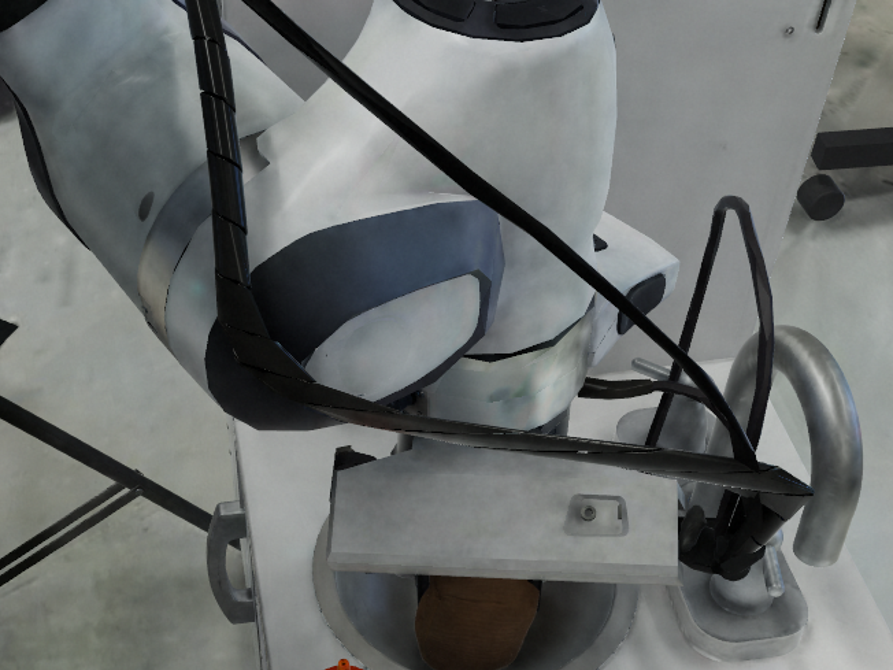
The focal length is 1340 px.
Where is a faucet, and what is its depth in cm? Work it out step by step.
Pixel: (821, 546)
Edges: (806, 331), (836, 561)
Size in pixels = sqrt((836 - 806)^2 + (561 - 331)^2) = 232 px
Physical size: about 9.8 cm
Depth = focal length * physical size / size in pixels = 1340 * 9.8 / 232 = 56.6 cm
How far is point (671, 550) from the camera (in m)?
0.496
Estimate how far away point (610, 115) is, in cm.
44.7
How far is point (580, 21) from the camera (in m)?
0.415
